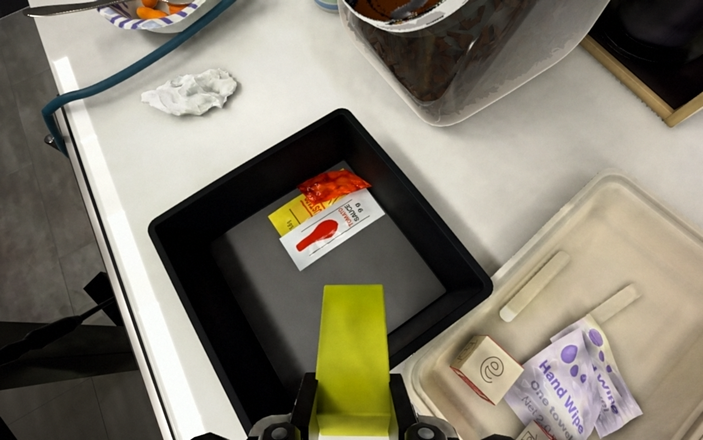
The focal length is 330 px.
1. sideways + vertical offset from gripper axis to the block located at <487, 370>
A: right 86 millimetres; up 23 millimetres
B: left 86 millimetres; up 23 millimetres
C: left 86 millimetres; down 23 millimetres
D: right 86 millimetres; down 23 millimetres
D: right 86 millimetres; down 23 millimetres
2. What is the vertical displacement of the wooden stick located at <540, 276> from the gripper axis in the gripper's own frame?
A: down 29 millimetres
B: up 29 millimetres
B: up 29 millimetres
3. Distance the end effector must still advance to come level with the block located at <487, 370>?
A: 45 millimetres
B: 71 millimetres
B: 71 millimetres
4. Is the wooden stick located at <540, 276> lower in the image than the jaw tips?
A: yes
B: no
B: no
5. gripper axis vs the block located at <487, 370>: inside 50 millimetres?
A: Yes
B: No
B: No
